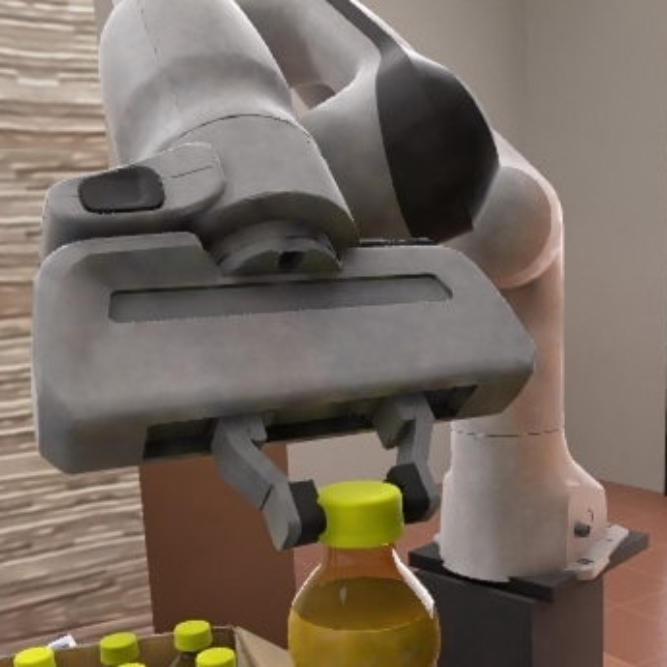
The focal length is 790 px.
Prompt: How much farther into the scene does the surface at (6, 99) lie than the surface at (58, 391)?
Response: 1061 mm

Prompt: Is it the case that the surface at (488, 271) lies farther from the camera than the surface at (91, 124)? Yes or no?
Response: no

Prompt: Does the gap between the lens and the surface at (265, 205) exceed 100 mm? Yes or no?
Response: yes

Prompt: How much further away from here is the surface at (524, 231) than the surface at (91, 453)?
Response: 404 mm

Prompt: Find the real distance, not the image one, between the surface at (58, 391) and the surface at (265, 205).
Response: 108 mm

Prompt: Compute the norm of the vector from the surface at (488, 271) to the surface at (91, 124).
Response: 921 mm

